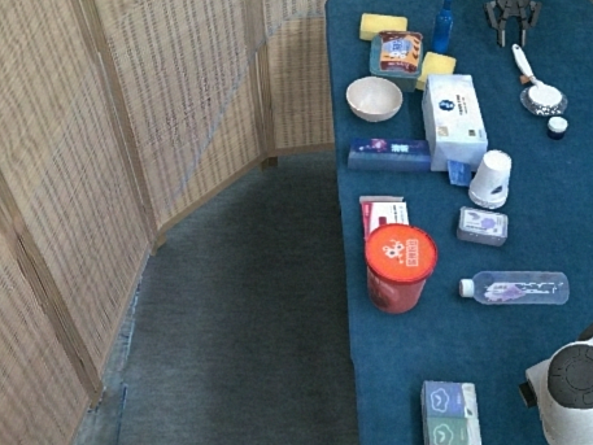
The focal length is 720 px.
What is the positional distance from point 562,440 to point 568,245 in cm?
58.5

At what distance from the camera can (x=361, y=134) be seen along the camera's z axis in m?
1.53

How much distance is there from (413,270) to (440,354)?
15.4 centimetres

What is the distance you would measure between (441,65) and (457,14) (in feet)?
0.83

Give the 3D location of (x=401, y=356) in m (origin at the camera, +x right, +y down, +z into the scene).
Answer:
(0.174, 0.221, 1.202)

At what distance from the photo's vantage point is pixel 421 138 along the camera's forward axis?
1523 mm

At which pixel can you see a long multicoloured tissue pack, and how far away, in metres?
[443,444], 1.061 metres

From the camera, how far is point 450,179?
1423mm

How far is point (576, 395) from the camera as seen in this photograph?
29.49 inches

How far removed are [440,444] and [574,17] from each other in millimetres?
1224

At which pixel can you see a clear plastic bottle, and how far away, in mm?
(531, 284), 1223 mm

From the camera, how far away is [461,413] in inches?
42.92

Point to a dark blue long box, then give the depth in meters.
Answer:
(360, 160), 1.443 meters

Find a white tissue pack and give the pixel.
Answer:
[448,148]

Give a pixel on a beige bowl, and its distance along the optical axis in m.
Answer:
(370, 100), 1.581 m

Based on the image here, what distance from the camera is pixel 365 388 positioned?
116.6 centimetres

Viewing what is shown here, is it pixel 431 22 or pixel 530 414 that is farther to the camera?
pixel 431 22

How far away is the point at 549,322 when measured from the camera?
124.1cm

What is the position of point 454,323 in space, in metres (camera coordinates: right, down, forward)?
(0.272, 0.173, 1.240)

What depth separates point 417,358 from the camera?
1199mm

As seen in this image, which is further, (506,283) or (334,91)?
(334,91)

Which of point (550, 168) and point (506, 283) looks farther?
point (550, 168)
